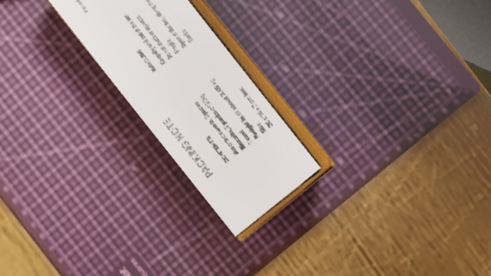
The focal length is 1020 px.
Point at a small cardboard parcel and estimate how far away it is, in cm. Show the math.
Pixel: (155, 1)
Opposite edges: (125, 98), (221, 21)
Size in pixels = sqrt((221 - 125)^2 + (98 - 21)^2) = 123 px
Real size ≈ 6.7 cm
Depth = focal length * real size / size in pixels = 1020 * 6.7 / 123 = 55.6 cm
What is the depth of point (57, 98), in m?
0.698
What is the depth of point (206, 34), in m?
0.561
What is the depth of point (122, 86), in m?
0.561
